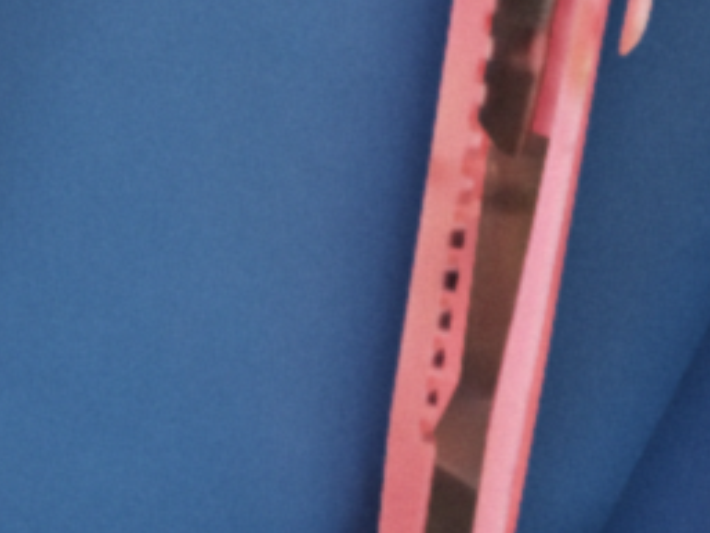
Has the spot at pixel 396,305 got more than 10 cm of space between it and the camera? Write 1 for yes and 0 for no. 1
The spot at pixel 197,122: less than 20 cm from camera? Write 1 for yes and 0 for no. 1
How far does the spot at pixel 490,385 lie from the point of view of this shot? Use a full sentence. Along the camera's viewing axis, the spot at pixel 490,385 is 17.6 cm out.
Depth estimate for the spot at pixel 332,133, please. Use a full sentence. The spot at pixel 332,133 sits 16.4 cm from the camera.
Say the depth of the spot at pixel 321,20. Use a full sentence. The spot at pixel 321,20 sits 15.7 cm from the camera.
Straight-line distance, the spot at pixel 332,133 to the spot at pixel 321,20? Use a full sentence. distance from the spot at pixel 332,133 to the spot at pixel 321,20 is roughly 1.3 cm
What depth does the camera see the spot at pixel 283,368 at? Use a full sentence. In camera coordinates, the spot at pixel 283,368 has a depth of 17.6 cm.
